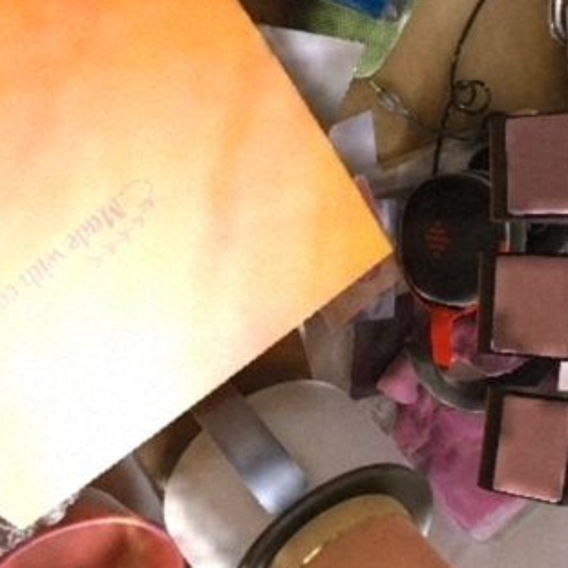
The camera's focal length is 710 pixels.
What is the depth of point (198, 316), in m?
0.406
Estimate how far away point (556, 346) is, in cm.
15.3
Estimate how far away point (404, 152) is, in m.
0.522
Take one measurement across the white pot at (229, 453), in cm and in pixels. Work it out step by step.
Physical span: about 16.4 cm
Edges: (191, 566), (370, 419)
Span in the image = sqrt((370 - 191)^2 + (566 - 419)^2) = 232 px
